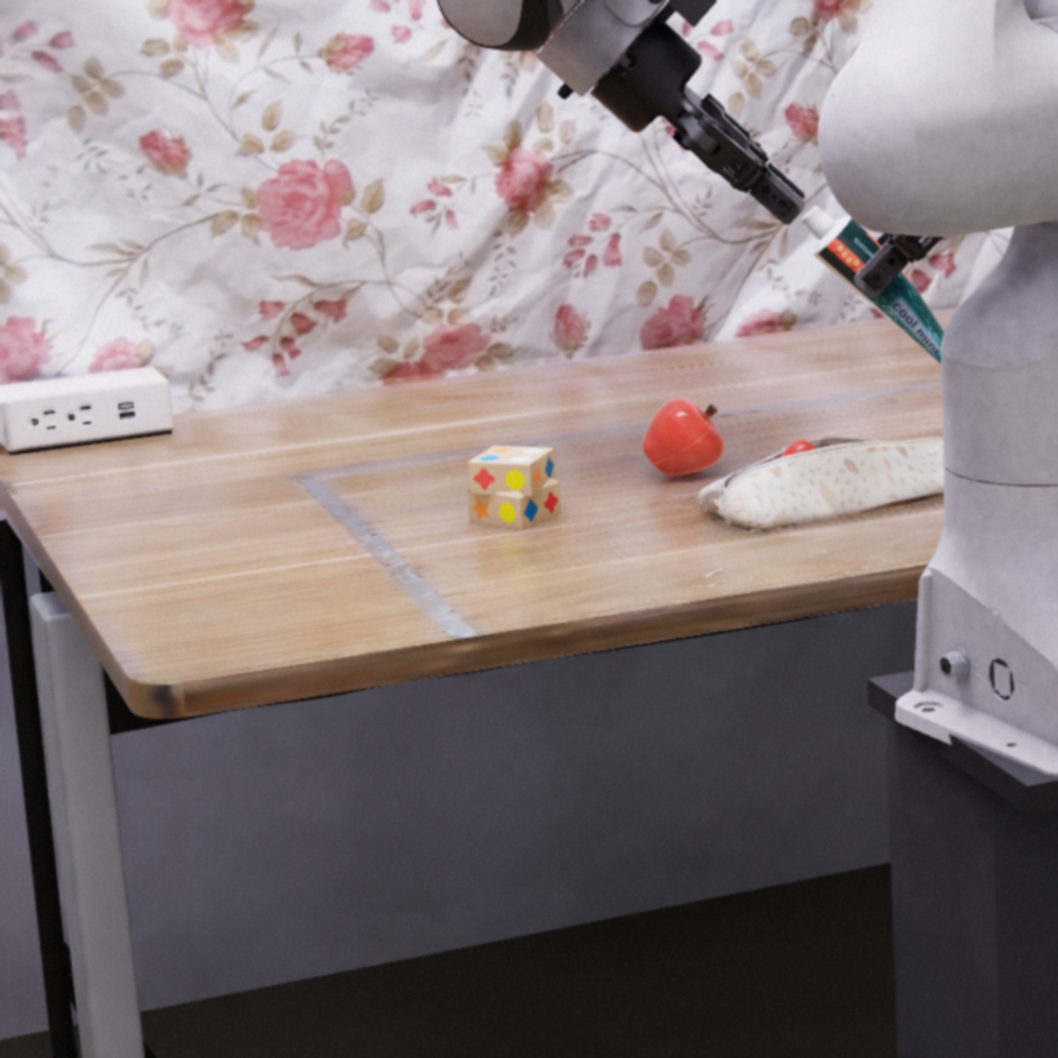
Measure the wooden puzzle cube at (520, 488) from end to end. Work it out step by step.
True size ≈ 6.6 cm
Edge pixels: (470, 488), (558, 488)
Apparent size = 558 - 470 = 88 px
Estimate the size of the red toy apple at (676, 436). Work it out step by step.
True size ≈ 5.8 cm
Edge pixels: (642, 443), (717, 428)
Apparent size = √((717 - 642)² + (443 - 428)²) = 76 px
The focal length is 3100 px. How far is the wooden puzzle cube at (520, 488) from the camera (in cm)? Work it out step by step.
Depth = focal length × true size / apparent size = 3100 × 6.6 / 88 = 232.5 cm
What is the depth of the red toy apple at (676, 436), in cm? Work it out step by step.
Depth = focal length × true size / apparent size = 3100 × 5.8 / 76 = 236.6 cm
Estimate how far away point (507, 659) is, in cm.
201.4
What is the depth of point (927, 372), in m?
2.631
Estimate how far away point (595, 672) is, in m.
3.684
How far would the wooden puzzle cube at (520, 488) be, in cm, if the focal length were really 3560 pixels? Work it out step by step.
Depth = focal length × true size / apparent size = 3560 × 6.6 / 88 = 267.0 cm
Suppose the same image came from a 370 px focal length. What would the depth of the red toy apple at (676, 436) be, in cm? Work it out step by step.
Depth = focal length × true size / apparent size = 370 × 5.8 / 76 = 28.2 cm
